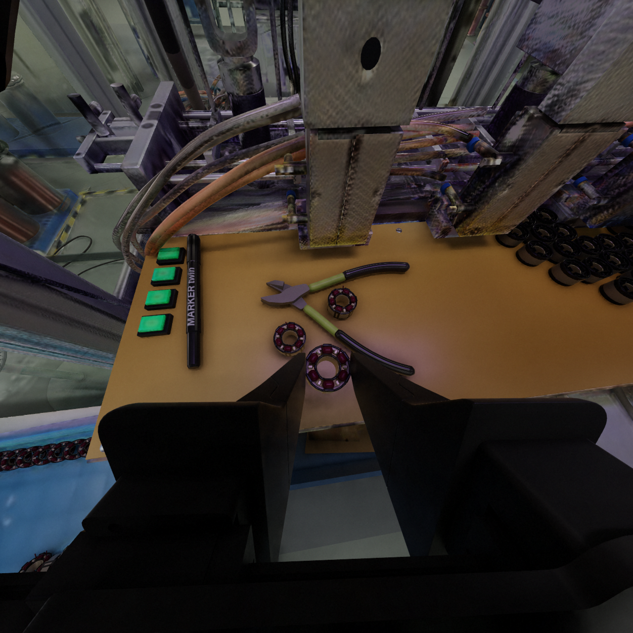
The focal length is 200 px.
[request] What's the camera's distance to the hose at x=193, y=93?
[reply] 32.9 cm.
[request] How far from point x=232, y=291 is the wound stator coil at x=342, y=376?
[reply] 14.1 cm.
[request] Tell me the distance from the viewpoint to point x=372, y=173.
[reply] 13.5 cm.
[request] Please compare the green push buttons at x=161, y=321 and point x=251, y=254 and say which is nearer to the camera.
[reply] The green push buttons at x=161, y=321.
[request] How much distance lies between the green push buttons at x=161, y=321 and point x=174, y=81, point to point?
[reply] 82.7 cm.
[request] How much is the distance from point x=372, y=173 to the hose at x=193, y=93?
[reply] 41.8 cm.
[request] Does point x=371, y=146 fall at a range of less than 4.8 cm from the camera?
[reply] No.
